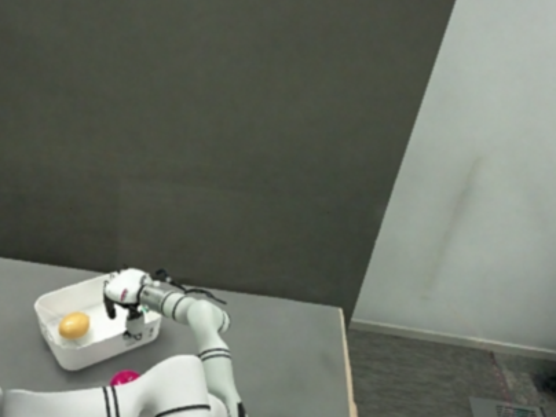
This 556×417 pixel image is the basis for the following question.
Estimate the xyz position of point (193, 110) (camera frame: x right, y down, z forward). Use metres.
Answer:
(-0.226, -0.259, 1.653)

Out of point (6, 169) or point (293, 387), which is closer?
point (293, 387)

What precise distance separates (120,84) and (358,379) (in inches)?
63.70

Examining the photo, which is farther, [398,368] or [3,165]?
[398,368]

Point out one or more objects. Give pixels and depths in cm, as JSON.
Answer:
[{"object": "yellow lemon", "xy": [70, 325], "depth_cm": 144.9}]

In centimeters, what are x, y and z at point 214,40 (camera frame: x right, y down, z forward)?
(-16.0, -41.3, 155.2)

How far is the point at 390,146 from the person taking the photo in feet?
5.61

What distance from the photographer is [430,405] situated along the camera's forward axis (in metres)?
2.54

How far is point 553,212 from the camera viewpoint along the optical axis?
98.09 inches

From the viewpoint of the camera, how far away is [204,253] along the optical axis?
1913mm

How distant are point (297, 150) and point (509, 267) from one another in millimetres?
1355

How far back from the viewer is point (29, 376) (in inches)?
53.92

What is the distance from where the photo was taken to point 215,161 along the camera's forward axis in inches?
68.34

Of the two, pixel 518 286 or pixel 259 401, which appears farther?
pixel 518 286

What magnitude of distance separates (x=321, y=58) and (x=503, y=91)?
93.3 cm

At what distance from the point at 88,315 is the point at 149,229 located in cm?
42.0

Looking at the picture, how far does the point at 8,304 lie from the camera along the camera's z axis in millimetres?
1546

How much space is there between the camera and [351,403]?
147.8 centimetres
